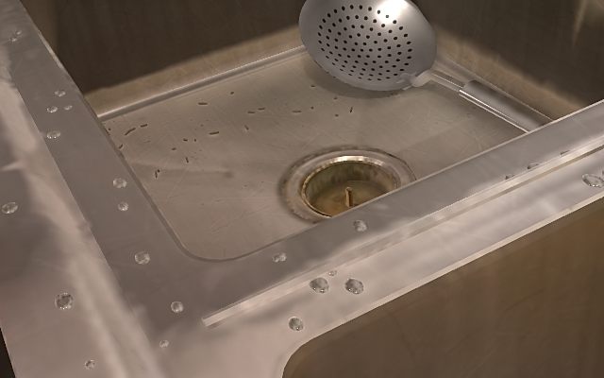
**Question:** I wonder if the perforated skimmer located at x=335, y=36 is further away from the camera than the surface at x=418, y=189. (Y/N)
**Answer:** Y.

**Question:** I wonder if the surface at x=414, y=63 is further away from the camera than the surface at x=535, y=119. (Y/N)
**Answer:** Y.

**Question:** I wonder if the surface at x=492, y=156 is further away from the camera than the surface at x=326, y=309. (Y/N)
**Answer:** Y.

